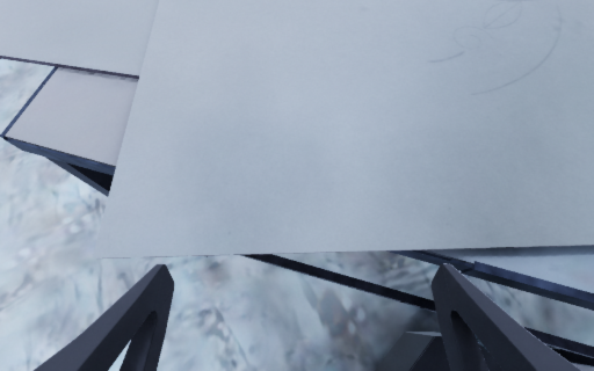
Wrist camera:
1. How far does the surface at (392,358) lie from the point of view of this shot? Answer in a sentence.
Looking through the camera, the surface at (392,358) is about 0.788 m away.
2. By what amount is the surface at (16,50) deeper than the surface at (497,342)? Answer in a sentence.
The depth gap between the surface at (497,342) and the farther surface at (16,50) is 0.308 m.
3. Looking at this photo, what's the depth of the surface at (67,152)? Answer in a sentence.
The estimated depth of the surface at (67,152) from the camera is 0.330 m.
4. Say whether the surface at (185,86) is located less than 0.21 m from the camera that shot this.
Nope.
5. Which is farther away in this picture, the surface at (217,189) or the surface at (91,361)? Answer in a sentence.
Between the surface at (217,189) and the surface at (91,361), the more distant from the lens is the surface at (217,189).
